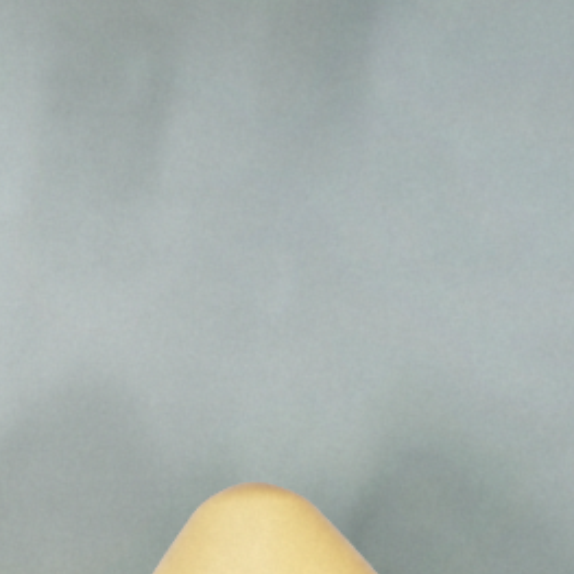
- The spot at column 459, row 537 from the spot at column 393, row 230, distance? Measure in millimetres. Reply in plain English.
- roughly 50mm
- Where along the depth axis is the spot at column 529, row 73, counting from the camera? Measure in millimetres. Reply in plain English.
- About 132mm.
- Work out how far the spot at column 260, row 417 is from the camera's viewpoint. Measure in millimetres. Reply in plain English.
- It's about 133mm away.
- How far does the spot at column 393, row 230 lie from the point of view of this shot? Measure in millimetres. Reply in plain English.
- Depth: 132mm.
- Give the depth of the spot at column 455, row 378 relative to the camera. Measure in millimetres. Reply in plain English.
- I'd estimate 135mm.
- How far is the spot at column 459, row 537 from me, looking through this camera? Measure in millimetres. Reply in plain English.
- Approximately 137mm.
